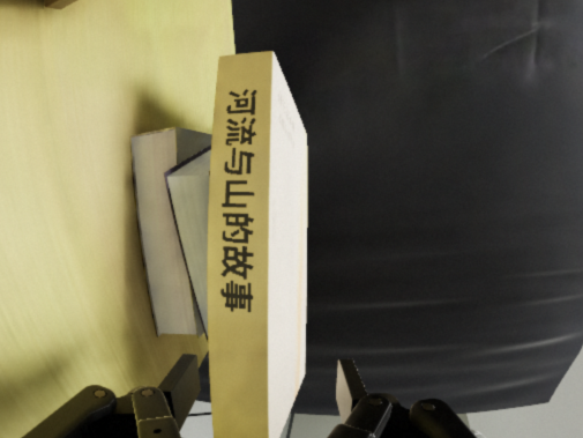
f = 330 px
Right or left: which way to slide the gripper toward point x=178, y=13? left
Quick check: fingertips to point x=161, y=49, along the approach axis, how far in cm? 10.9
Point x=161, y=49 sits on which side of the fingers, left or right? left
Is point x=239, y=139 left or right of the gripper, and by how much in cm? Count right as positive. -2.0
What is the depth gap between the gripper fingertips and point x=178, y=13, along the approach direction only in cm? 13.2
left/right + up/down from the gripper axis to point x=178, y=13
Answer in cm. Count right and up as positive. [-10.1, 28.3]
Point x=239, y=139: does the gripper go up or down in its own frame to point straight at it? up
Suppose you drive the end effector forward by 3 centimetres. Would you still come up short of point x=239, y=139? Yes
